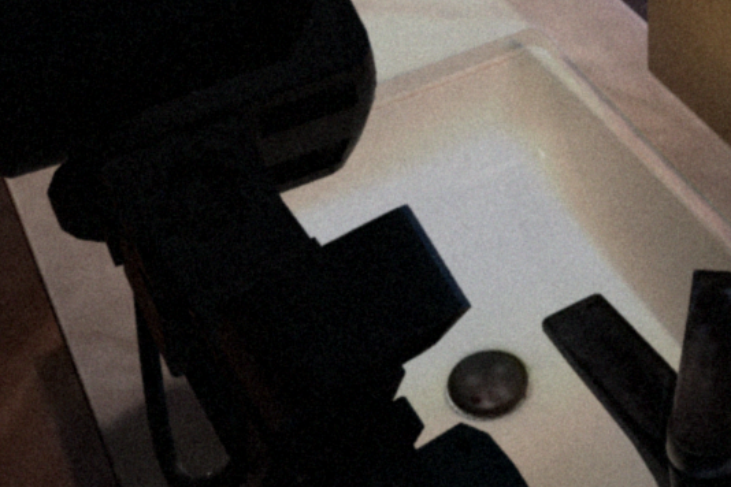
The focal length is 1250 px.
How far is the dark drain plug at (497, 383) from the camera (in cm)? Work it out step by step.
Actual span ≈ 6.7 cm
Opposite edges: (447, 383), (528, 383)
Span in pixels = 528 − 447 = 81 px
Distance = focal length × actual span ÷ span in pixels = 1250 × 6.7 ÷ 81 = 103.4 cm
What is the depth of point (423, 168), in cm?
115.2
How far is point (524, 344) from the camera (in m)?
1.061
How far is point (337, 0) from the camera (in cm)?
38.2
